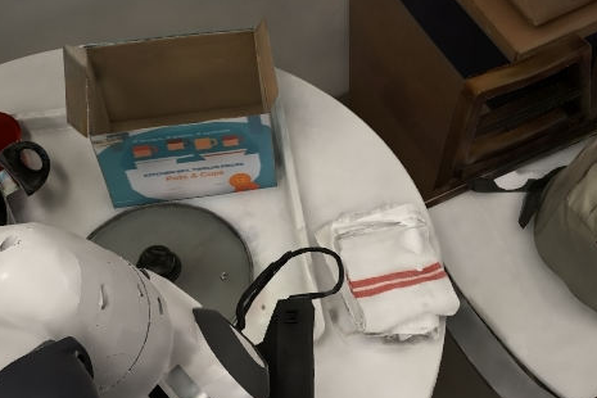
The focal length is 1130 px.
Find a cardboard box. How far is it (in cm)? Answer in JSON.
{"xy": [168, 132], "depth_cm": 148.2}
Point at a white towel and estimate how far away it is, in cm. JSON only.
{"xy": [401, 294], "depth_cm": 149.6}
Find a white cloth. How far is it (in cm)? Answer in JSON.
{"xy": [424, 328], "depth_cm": 147.8}
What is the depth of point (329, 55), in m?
2.457
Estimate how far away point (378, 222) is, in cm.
155.4
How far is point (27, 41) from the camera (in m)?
1.963
